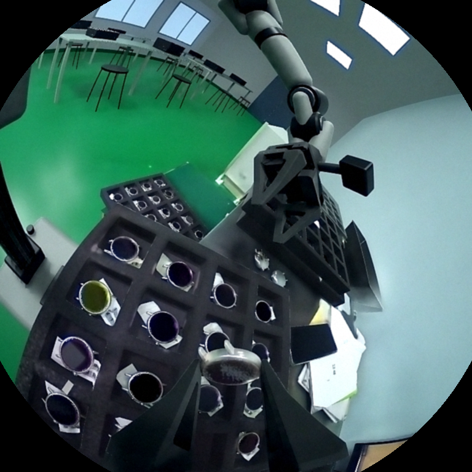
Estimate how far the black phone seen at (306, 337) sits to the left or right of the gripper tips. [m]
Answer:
right by 0.15m
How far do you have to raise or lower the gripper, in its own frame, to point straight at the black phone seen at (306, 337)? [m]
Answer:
down by 0.19m
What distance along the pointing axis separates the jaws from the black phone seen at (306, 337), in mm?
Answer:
172mm
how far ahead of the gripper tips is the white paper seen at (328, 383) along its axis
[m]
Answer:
0.10m
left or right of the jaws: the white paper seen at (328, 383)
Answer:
right
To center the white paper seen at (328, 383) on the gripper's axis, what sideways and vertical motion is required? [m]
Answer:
right by 0.21m / down by 0.28m
